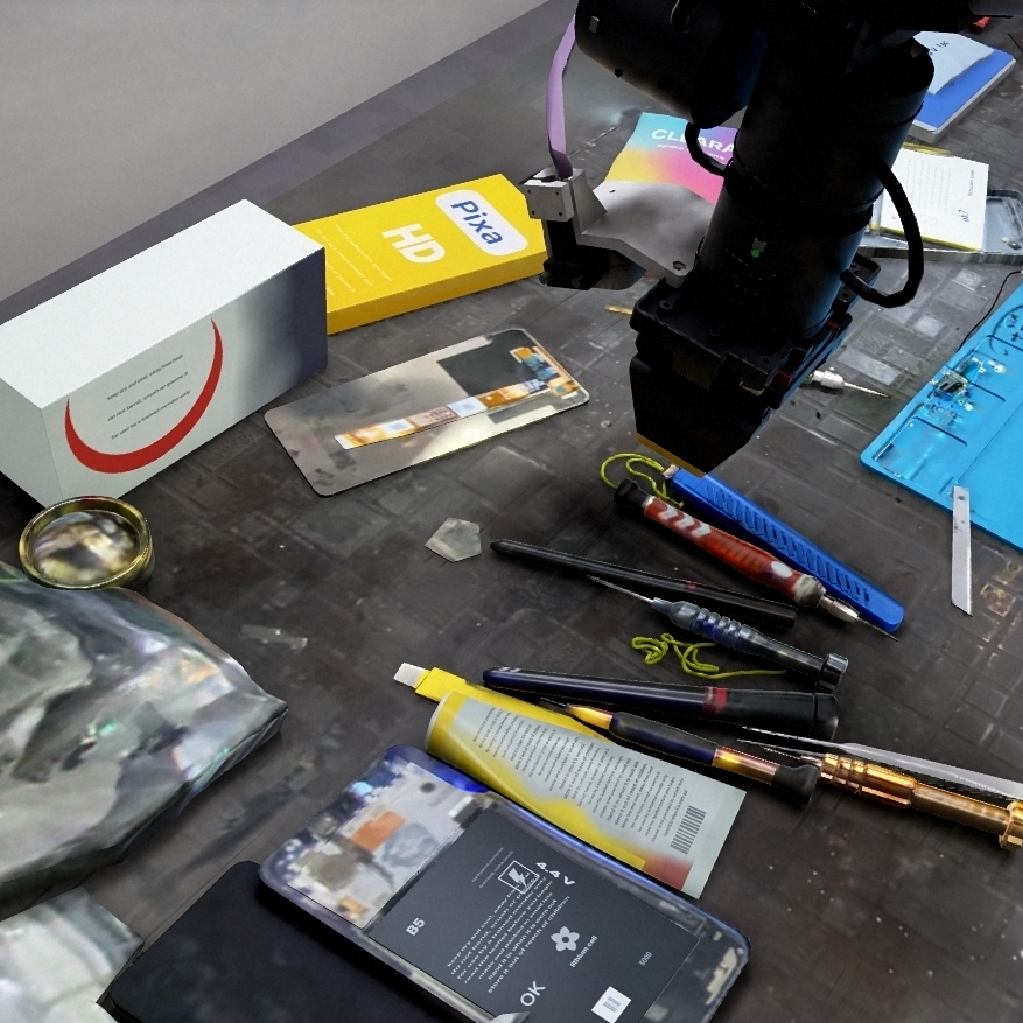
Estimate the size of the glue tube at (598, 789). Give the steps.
Physical size ≈ 12.9 cm
Edges: (432, 715), (722, 845)
Size in the image = √((722 - 432)² + (845 - 715)²) = 318 px
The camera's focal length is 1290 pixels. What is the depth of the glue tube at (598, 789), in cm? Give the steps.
Distance from the camera = focal length · physical size / size in the image = 1290 · 12.9 / 318 = 52.3 cm
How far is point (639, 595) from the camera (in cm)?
60.1
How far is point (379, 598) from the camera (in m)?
0.60
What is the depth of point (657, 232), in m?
0.53
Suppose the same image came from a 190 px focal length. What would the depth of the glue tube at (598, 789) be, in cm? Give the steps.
Distance from the camera = focal length · physical size / size in the image = 190 · 12.9 / 318 = 7.7 cm
